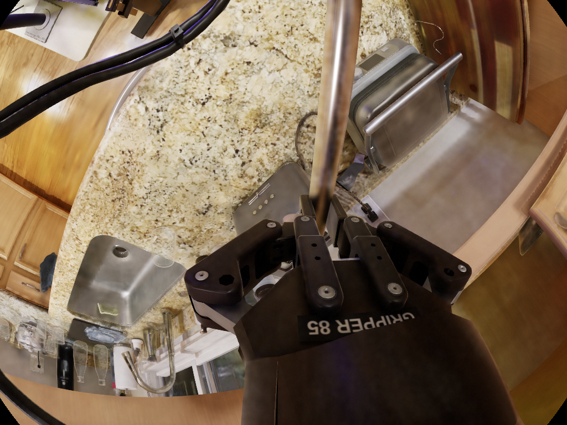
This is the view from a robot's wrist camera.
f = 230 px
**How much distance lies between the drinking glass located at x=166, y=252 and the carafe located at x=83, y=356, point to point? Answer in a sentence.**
The drinking glass located at x=166, y=252 and the carafe located at x=83, y=356 sit about 125.8 cm from each other.

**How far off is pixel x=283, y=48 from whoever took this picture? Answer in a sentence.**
Seen from the camera, pixel x=283, y=48 lies at a depth of 42.5 cm.

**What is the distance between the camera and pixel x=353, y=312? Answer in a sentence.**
Pixel x=353, y=312 appears at a camera distance of 7.2 cm.

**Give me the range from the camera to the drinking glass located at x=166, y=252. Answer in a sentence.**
From the viewpoint of this photo, the drinking glass located at x=166, y=252 is 58.8 cm away.

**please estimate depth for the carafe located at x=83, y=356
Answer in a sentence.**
The estimated depth of the carafe located at x=83, y=356 from the camera is 87.8 cm.

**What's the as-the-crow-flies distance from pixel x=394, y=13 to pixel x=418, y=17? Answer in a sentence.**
From pixel x=394, y=13 to pixel x=418, y=17 it is 8.0 cm.

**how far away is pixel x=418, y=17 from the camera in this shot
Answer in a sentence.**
Seen from the camera, pixel x=418, y=17 lies at a depth of 40.6 cm.

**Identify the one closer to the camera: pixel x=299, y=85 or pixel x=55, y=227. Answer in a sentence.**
Comparing pixel x=299, y=85 and pixel x=55, y=227, the smaller distance from the camera belongs to pixel x=299, y=85.

